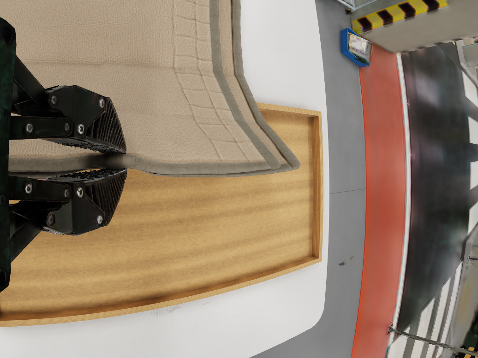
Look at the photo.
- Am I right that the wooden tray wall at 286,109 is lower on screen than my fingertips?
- No.
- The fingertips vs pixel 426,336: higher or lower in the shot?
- The fingertips are higher in the shot.
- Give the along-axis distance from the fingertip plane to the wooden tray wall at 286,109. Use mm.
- Something like 254 mm.
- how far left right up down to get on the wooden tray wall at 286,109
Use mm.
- Move 141 mm right and 82 mm up.
